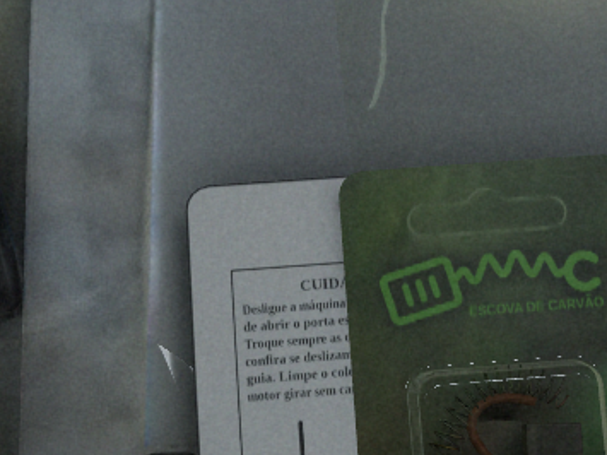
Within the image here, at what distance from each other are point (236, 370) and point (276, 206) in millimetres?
32

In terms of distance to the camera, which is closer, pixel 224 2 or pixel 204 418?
pixel 204 418

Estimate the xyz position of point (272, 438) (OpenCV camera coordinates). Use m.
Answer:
(-0.006, 0.039, 0.232)

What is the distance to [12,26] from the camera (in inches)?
10.33

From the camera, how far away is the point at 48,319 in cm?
25.0

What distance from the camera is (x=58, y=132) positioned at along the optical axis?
0.838 feet

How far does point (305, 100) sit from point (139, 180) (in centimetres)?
3.7

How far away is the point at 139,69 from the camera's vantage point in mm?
257

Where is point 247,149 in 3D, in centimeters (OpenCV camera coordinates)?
(-1.1, -1.6, 25.4)

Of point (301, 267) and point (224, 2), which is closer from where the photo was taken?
point (301, 267)

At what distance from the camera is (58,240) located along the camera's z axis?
9.92 inches

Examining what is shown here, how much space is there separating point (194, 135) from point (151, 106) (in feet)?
0.035

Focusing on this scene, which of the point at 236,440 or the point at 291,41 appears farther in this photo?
the point at 291,41

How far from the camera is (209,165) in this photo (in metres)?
0.253

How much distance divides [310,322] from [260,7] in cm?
6.7

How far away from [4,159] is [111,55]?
0.030 m

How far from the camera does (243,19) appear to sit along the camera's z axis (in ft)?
0.846

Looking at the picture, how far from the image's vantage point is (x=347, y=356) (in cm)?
23.4

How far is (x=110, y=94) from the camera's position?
256 millimetres

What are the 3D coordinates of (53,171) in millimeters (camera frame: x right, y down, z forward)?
(-49, -11, 254)
